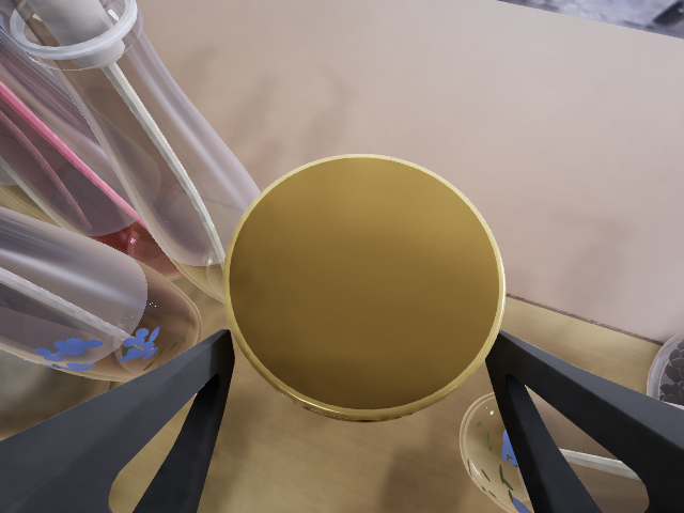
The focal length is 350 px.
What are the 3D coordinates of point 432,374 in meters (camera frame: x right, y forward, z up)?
(0.025, 0.095, -0.032)

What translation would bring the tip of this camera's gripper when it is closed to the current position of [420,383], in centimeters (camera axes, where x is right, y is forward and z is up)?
(1.5, -2.7, -0.4)

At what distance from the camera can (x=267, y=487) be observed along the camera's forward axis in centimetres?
23.0

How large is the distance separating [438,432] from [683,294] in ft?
0.768

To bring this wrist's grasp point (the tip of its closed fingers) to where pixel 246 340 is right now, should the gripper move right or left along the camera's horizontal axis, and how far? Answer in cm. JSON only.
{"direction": "left", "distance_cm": 3.4}

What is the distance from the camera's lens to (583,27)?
42.0 cm

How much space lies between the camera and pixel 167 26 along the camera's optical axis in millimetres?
421

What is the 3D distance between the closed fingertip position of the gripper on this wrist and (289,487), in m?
0.169

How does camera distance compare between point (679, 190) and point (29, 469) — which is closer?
point (29, 469)

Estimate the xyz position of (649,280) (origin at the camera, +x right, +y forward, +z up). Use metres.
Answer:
(0.256, 0.289, -0.020)

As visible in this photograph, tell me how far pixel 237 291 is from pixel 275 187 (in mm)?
39

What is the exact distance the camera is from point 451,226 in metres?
0.113

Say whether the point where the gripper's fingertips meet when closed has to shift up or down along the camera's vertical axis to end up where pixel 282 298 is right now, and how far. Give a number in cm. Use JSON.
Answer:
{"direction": "up", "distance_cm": 1.8}

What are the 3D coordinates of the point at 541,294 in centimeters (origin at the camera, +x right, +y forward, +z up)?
(16.3, 28.4, -3.1)

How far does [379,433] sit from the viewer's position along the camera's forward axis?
0.243 meters

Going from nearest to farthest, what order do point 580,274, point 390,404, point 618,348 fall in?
point 390,404 < point 618,348 < point 580,274

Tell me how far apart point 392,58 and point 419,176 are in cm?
34.2

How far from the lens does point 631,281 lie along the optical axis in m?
0.289

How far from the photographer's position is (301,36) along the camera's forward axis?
16.26 inches

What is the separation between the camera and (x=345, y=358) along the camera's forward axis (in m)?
0.096

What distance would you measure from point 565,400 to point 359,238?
0.222ft

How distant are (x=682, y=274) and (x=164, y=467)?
0.390 metres

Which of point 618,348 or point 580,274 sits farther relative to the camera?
point 580,274

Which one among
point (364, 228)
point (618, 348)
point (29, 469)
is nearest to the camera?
point (29, 469)

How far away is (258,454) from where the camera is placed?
23.8cm

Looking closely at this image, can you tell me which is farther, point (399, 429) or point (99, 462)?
point (399, 429)

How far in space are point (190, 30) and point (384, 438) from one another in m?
0.484
